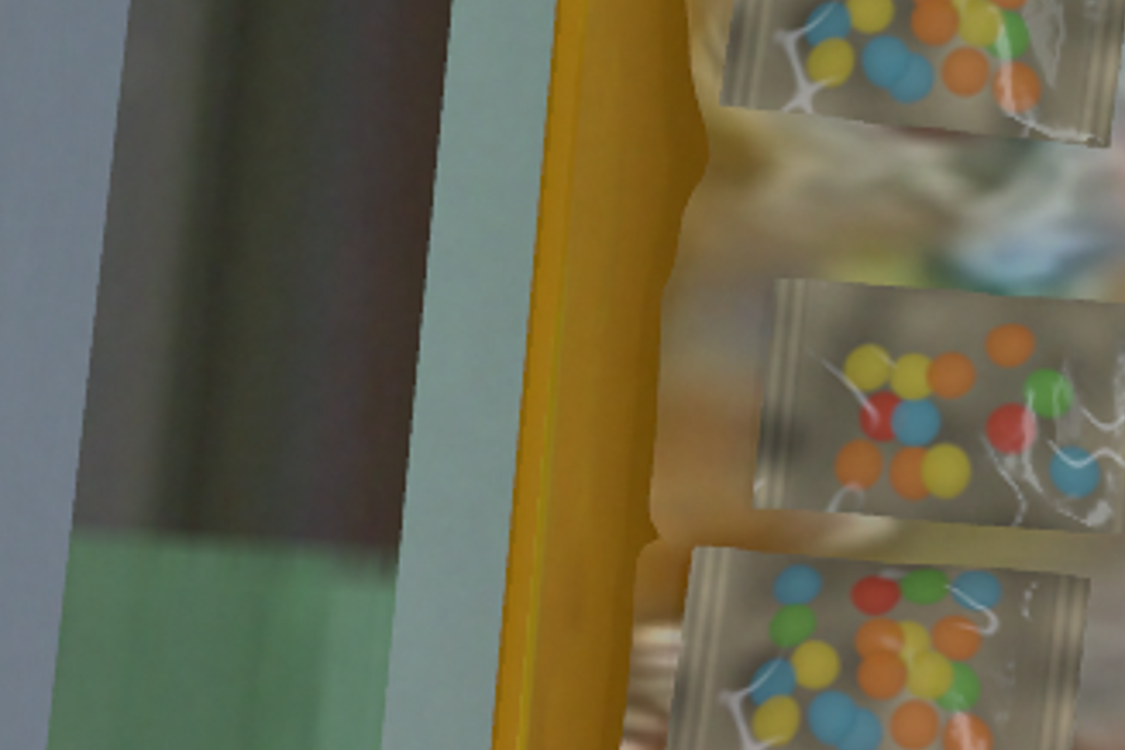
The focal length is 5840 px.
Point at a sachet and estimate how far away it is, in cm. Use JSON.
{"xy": [844, 689], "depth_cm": 45.9}
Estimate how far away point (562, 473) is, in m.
0.467
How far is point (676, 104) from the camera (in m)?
0.494
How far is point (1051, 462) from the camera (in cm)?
46.4
